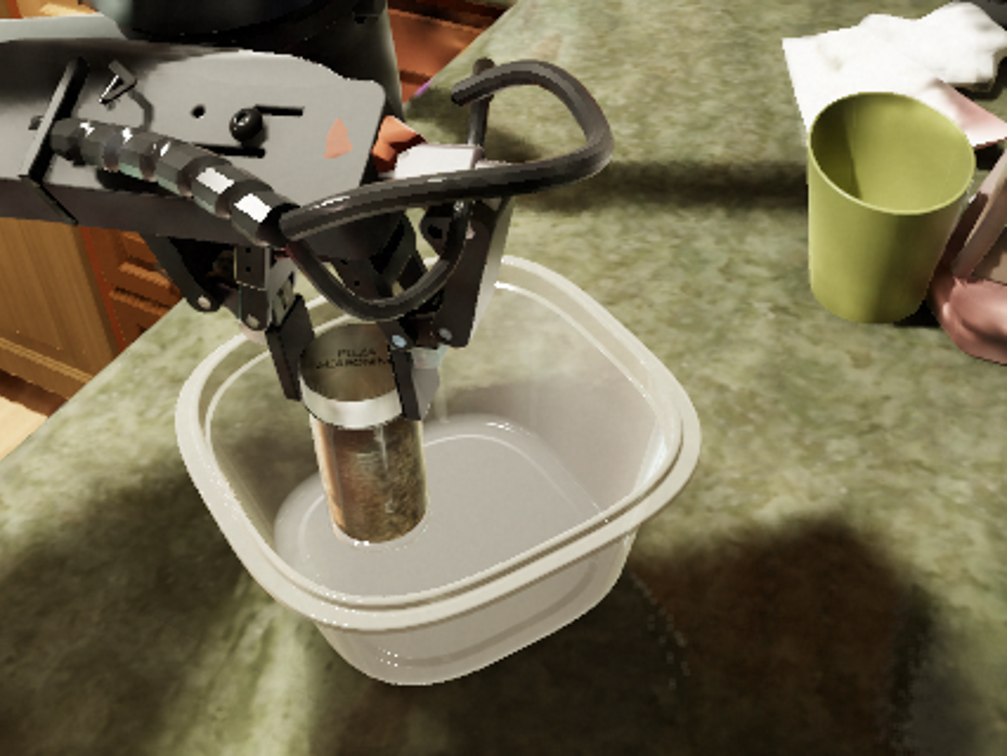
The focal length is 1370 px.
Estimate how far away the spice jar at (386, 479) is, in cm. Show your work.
True size ≈ 4.0 cm
Edges: (324, 487), (427, 475)
Apparent size = sqrt((427 - 324)^2 + (487 - 475)^2) = 104 px
Distance from the camera = focal length * true size / apparent size = 1370 * 4.0 / 104 = 52.7 cm
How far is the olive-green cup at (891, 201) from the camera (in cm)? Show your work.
True size ≈ 11.5 cm
Edges: (891, 92), (891, 323)
Apparent size = 323 - 92 = 231 px
Distance from the camera = focal length * true size / apparent size = 1370 * 11.5 / 231 = 68.2 cm
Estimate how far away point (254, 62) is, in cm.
33.1
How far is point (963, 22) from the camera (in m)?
0.829
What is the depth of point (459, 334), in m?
0.450
